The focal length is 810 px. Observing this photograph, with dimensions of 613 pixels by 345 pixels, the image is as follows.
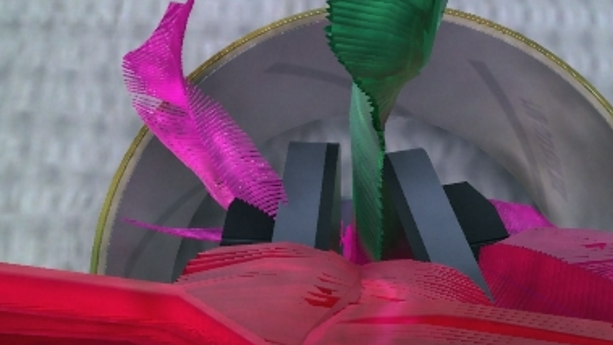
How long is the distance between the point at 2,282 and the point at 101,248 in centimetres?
10.1

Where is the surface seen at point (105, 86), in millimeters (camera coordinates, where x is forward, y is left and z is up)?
(187, 46, 20)

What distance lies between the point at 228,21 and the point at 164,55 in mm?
82

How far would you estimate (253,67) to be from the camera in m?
0.14

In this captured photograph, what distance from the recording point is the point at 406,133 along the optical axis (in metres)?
0.18

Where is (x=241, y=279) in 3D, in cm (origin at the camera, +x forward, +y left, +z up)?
(6.8, 0.5, -0.9)

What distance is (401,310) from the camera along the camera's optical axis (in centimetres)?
4.3

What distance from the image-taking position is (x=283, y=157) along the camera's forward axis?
0.595 feet

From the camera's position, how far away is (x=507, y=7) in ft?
0.62

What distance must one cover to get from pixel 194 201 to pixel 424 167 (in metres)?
0.08

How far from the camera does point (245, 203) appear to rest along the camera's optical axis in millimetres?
105

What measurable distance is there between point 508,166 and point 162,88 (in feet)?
0.30

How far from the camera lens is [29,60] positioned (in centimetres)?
18.9

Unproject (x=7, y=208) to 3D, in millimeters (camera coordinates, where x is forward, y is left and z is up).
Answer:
(181, 65, -8)

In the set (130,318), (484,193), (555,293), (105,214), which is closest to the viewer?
(130,318)

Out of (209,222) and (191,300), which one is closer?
(191,300)

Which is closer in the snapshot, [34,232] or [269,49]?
[269,49]

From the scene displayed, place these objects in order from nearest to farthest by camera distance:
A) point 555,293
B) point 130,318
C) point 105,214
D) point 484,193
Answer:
point 130,318 < point 555,293 < point 105,214 < point 484,193

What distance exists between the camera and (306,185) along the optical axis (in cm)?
10.1

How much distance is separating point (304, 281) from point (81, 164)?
122mm

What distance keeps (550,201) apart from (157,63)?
9.3 centimetres

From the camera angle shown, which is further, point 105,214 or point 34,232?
point 34,232

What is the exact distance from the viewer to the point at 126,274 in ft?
0.45
